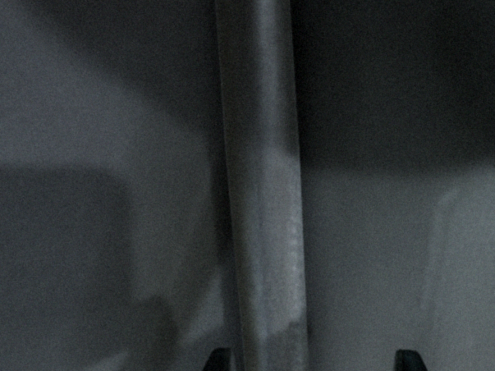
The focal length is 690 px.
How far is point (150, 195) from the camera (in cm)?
15.1
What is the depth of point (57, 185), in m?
0.148
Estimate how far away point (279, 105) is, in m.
0.131
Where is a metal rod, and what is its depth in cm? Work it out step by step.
Position in the image: (272, 100)
Edge pixels: (225, 149), (298, 144)
Span in the image = sqrt((298 - 225)**2 + (149 - 144)**2) = 73 px
Real span ~ 1.5 cm
Depth = focal length * real span / span in the image = 690 * 1.5 / 73 = 14.2 cm
